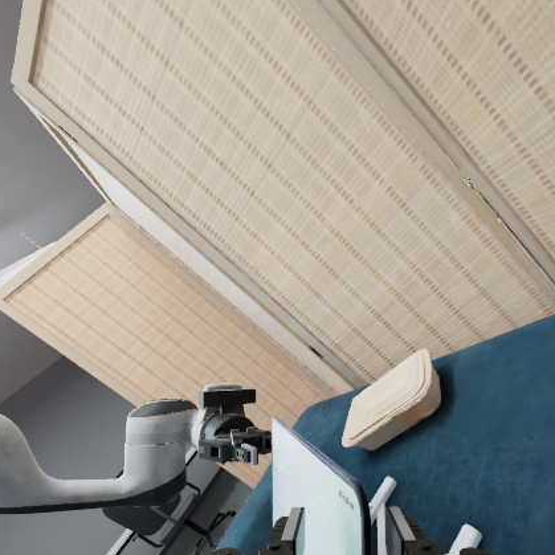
What distance is the beige lidded food box at pixel (419,408) from the camera at in centimeters? -> It's roughly 36.4 cm from the lens.
What distance is the spot at (223,319) from the camera at in centimeters? -> It's roughly 124.2 cm from the lens.
What distance is the spot at (362,359) from the camera at in centimeters? -> It's roughly 72.5 cm from the lens.
What distance is the spot at (191,93) from the camera at in centimeters? -> It's roughly 73.4 cm from the lens.
What distance is the spot at (398,48) from the camera at in centimeters? -> It's roughly 55.1 cm from the lens.
What distance is the spot at (119,341) from the camera at in centimeters? -> It's roughly 115.7 cm from the lens.
